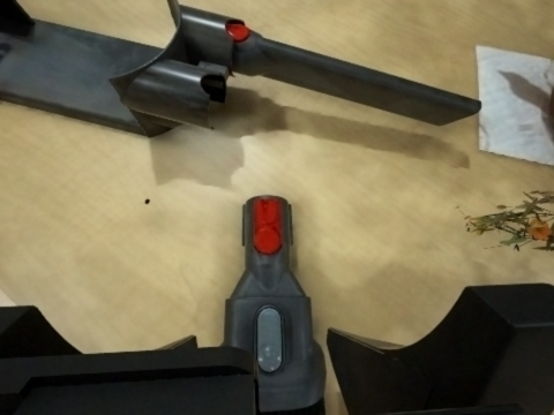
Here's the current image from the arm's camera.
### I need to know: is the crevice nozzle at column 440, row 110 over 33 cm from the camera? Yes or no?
No.

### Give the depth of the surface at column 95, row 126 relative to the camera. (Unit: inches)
10.1 in.

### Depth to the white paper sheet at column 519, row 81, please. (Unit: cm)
29.5 cm.

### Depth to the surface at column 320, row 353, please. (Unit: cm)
17.8 cm.

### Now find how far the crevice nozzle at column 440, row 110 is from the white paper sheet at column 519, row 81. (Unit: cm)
15.1 cm.

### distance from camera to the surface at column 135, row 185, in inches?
9.4 in.

